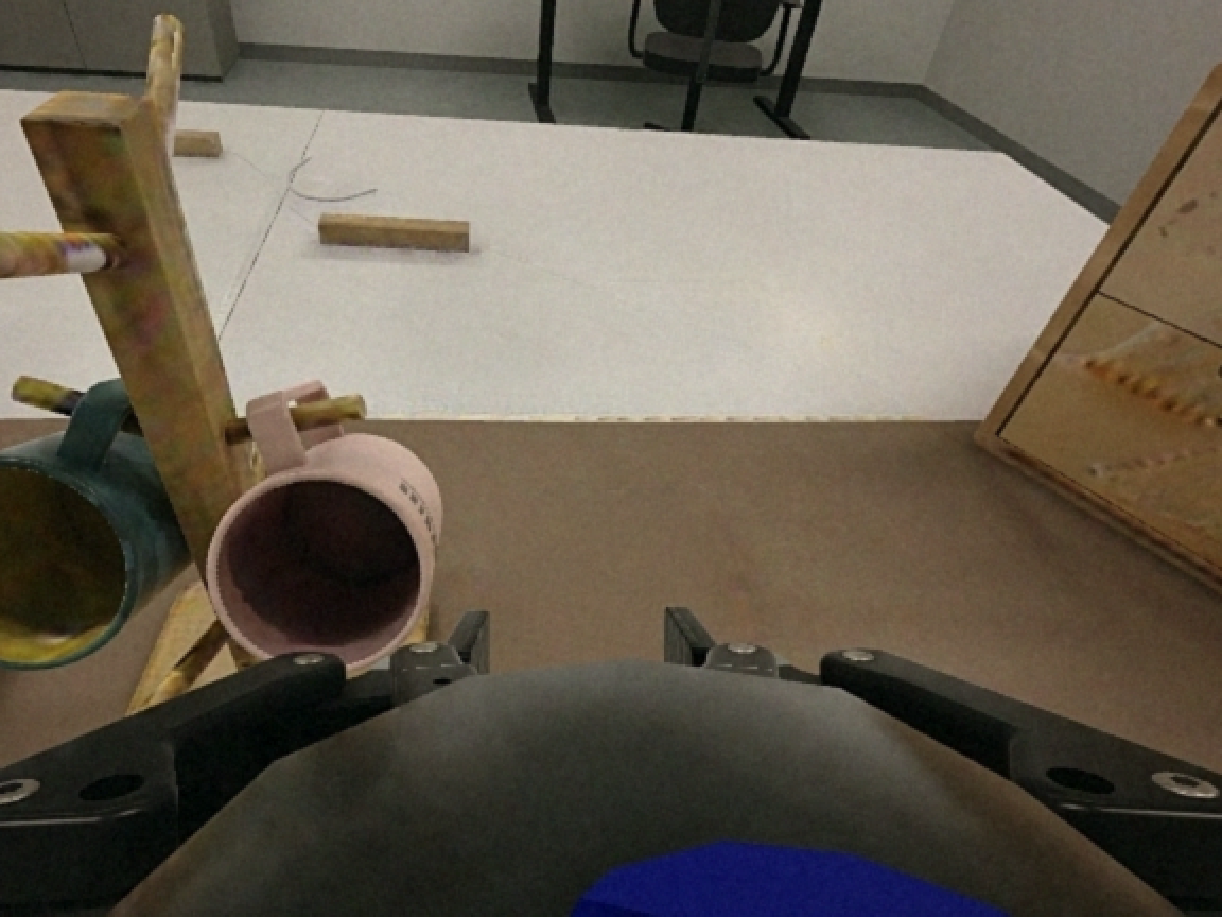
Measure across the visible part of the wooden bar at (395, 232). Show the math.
Actual size ≈ 17.5 cm
Edges: (318, 228), (468, 237)
Size in the image = √((468 - 318)² + (237 - 228)²) = 150 px
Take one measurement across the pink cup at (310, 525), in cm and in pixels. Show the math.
Actual size ≈ 7.5 cm
Edges: (232, 505), (436, 557)
Size in the image = √((436 - 232)² + (557 - 505)²) = 211 px
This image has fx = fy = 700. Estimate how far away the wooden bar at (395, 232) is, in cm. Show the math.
Distance from the camera = focal length × actual size / size in the image = 700 × 17.5 / 150 = 81.7 cm
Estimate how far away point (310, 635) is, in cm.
28.9
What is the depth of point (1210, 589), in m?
0.56
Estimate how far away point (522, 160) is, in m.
1.09
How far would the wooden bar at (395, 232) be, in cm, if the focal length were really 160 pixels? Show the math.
Distance from the camera = focal length × actual size / size in the image = 160 × 17.5 / 150 = 18.7 cm
